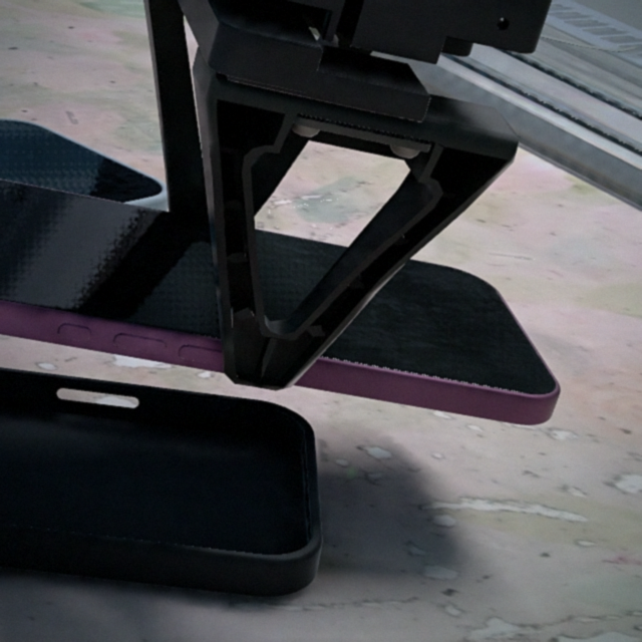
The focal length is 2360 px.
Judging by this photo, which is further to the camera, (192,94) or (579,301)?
(579,301)

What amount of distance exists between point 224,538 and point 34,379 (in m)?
0.068

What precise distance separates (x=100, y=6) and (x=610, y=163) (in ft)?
0.683

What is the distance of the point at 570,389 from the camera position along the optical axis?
0.629m

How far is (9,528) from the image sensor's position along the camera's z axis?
1.613 feet

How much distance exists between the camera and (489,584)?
0.523 metres

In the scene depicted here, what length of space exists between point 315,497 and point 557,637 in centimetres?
6.2

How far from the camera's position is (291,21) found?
46.1cm

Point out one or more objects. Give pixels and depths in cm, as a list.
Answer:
- black phone case (228, 505): 53.3 cm
- light blue phone case (163, 202): 68.6 cm

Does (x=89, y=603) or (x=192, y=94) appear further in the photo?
(x=192, y=94)

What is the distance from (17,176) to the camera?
0.683 metres

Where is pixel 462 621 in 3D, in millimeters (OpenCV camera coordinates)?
(30, 64, 507)

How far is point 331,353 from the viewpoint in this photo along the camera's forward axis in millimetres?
508

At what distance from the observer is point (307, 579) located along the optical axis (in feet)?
1.658

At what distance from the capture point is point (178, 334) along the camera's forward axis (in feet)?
1.624

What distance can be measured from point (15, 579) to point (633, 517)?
15.6 centimetres

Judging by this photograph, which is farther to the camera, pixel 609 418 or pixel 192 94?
pixel 609 418

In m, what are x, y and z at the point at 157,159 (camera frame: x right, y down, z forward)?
(-0.052, -0.051, 0.747)
